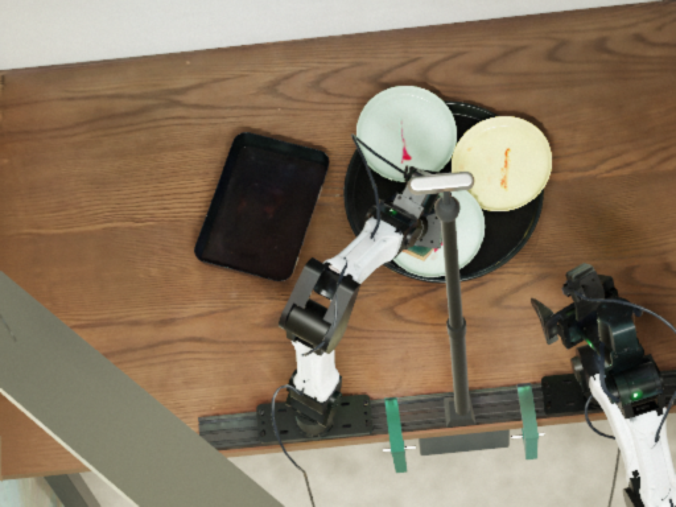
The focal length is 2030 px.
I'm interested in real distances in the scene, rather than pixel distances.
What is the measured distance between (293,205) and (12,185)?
52.9 cm

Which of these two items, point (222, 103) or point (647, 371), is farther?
point (222, 103)

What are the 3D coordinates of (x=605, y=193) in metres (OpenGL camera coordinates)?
(0.485, 0.109, -3.693)

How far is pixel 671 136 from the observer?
372.8cm

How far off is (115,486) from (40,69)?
2232 millimetres

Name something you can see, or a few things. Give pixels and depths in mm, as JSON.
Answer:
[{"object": "cream yellow plate", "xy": [526, 165], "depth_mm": 3699}, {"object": "rectangular black tray", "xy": [264, 193], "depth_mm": 3734}]

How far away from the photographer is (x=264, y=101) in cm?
381.5

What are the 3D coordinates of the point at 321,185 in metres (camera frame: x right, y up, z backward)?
(-0.030, 0.123, -3.691)

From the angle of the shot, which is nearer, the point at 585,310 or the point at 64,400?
the point at 64,400

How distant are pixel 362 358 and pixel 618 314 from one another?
624 mm

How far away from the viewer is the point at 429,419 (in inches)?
139.07

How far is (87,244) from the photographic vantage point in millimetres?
3727

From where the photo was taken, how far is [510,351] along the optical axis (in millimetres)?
3589

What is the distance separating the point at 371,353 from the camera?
3.606 metres

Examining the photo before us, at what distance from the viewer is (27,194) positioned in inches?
148.61

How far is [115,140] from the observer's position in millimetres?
3805

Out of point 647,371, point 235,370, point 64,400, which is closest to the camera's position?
point 64,400

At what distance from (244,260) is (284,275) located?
79 mm
